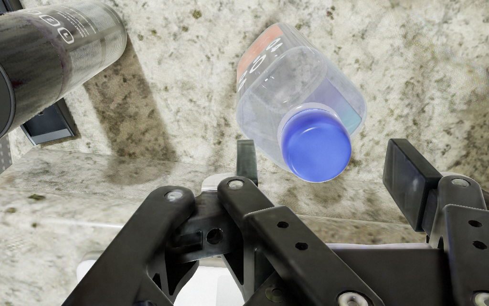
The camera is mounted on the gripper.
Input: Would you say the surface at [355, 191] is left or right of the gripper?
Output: right
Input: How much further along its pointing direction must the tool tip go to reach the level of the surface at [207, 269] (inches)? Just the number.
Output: 1.7
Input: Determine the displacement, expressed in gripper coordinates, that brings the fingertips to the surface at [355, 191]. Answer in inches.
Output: right: 2.8, down: 4.3 and forward: 6.0
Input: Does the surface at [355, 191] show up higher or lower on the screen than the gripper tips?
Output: lower
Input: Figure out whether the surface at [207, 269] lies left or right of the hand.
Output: left
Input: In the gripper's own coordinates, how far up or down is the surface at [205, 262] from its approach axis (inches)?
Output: down: 3.9
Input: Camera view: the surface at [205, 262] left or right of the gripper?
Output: left
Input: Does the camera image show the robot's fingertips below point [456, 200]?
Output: no
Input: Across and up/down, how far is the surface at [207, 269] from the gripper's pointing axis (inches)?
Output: left: 2.2 and down: 4.0
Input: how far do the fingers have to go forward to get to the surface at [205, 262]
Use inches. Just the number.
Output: 1.8
